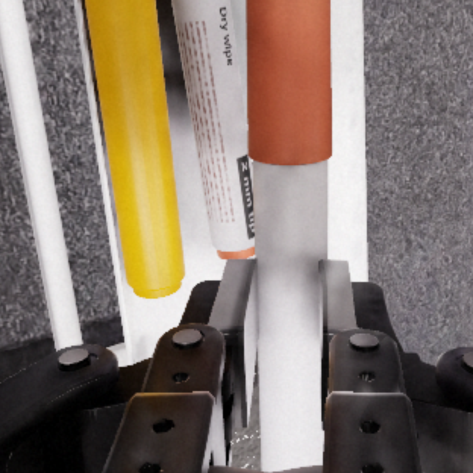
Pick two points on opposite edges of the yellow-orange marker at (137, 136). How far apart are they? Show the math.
Real size ≈ 1.9 cm
Edges: (106, 141), (169, 132)
Size in pixels = √((169 - 106)² + (141 - 132)²) = 64 px
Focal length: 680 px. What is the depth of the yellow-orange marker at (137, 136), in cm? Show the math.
Distance = focal length · real size / size in pixels = 680 · 1.9 / 64 = 20.2 cm
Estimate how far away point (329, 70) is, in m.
0.150
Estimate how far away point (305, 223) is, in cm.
15.5
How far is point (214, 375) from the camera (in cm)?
10.9
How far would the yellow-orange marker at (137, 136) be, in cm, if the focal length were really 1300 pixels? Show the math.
Distance = focal length · real size / size in pixels = 1300 · 1.9 / 64 = 38.6 cm
